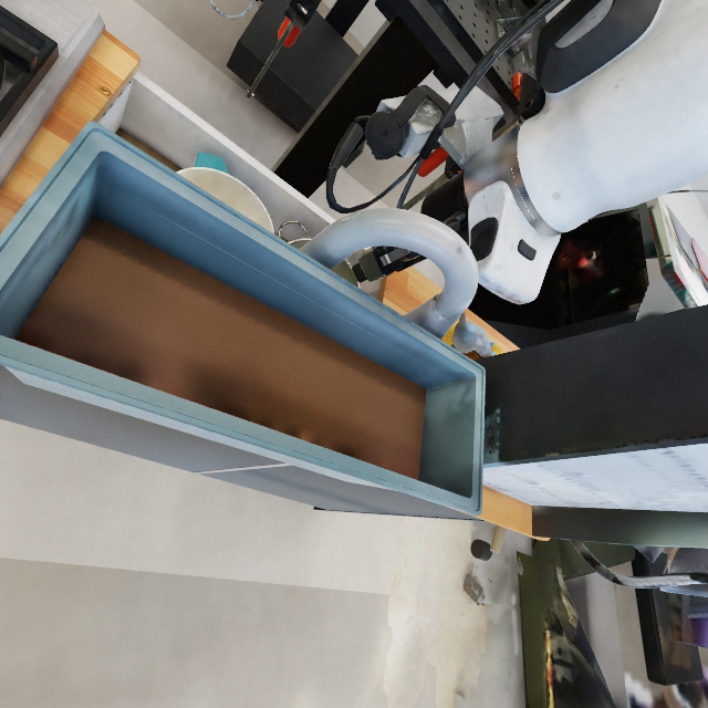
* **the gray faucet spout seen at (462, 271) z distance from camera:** 214mm
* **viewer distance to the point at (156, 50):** 1053mm
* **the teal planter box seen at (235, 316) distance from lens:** 218mm
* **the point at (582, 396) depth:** 251mm
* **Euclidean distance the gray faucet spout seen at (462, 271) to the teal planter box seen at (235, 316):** 127mm
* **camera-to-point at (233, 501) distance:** 881mm
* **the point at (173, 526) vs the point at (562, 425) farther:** the point at (173, 526)
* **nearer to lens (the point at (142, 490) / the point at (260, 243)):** the point at (260, 243)
